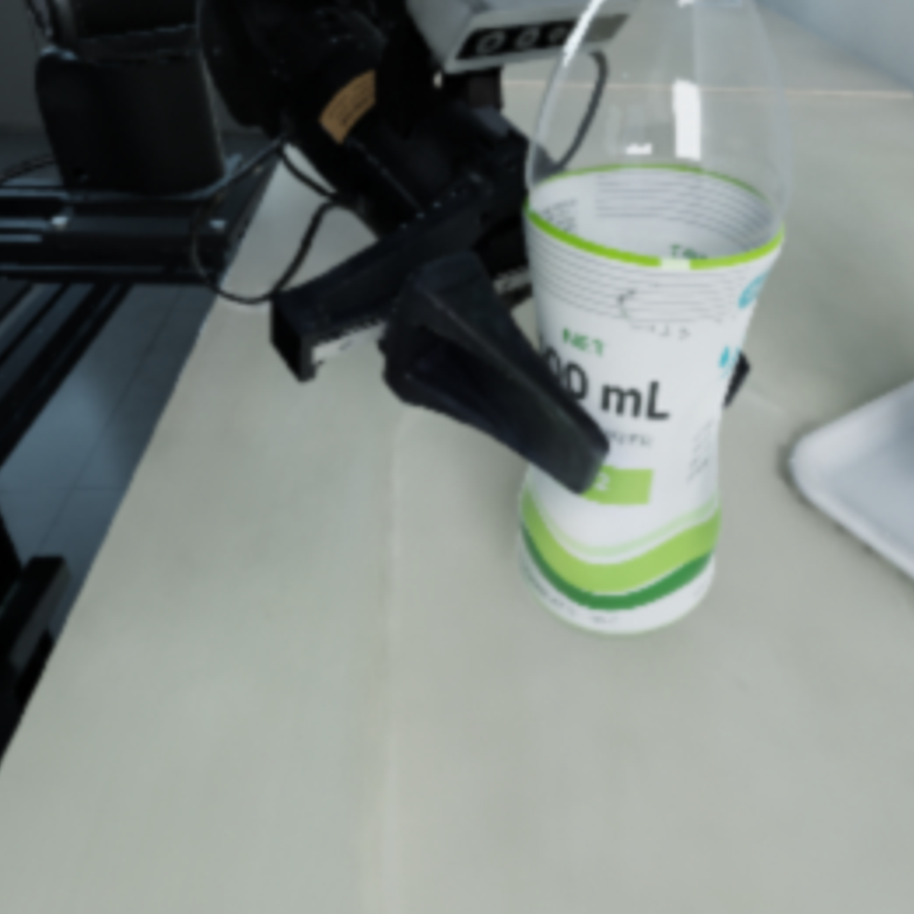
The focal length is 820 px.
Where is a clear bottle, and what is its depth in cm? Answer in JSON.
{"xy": [684, 96], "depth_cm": 17.9}
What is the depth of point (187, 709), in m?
0.267
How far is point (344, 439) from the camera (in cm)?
38.7
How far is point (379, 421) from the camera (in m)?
0.399
